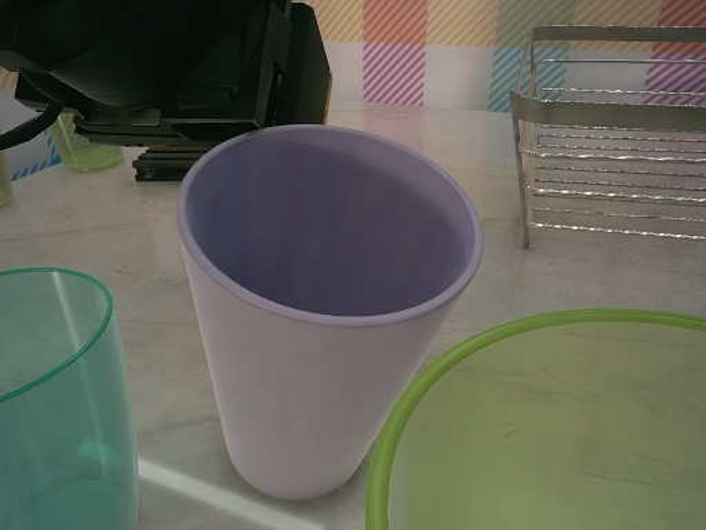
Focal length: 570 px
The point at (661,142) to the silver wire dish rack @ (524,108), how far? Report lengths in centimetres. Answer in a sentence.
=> The 3D distance between the point at (661,142) and the silver wire dish rack @ (524,108) comes to 34.9 cm.
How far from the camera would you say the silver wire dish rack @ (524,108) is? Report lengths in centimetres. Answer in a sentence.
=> The silver wire dish rack @ (524,108) sits 33.8 cm from the camera.
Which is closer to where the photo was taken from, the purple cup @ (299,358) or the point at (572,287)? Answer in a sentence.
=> Of the purple cup @ (299,358) and the point at (572,287), the lower depth value goes to the purple cup @ (299,358).
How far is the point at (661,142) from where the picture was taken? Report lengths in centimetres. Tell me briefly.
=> The depth at the point at (661,142) is 60.4 cm.
